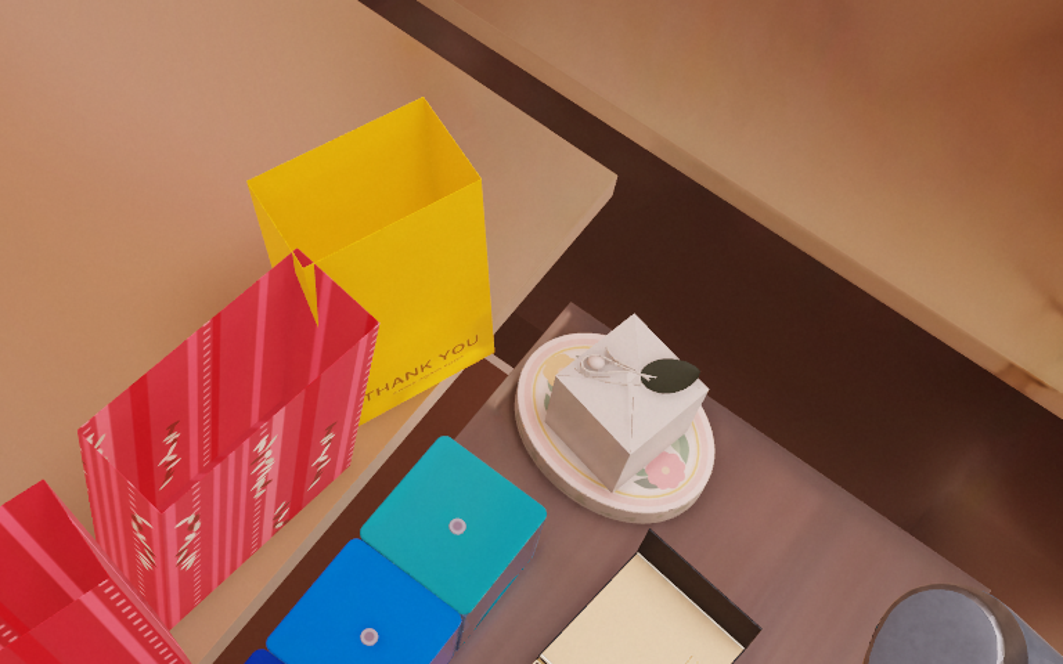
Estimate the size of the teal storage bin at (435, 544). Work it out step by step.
Actual size ~ 12.1 cm
Edges: (416, 580), (501, 474)
Size in the image = sqrt((501 - 416)**2 + (580 - 474)**2) = 136 px
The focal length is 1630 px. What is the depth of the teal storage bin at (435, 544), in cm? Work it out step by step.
Depth = focal length * actual size / size in the image = 1630 * 12.1 / 136 = 145.0 cm
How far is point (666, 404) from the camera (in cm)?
145.9
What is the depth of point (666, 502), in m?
1.529
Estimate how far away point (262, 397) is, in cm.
143.6
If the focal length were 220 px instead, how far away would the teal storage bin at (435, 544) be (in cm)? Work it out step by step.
Depth = focal length * actual size / size in the image = 220 * 12.1 / 136 = 19.6 cm
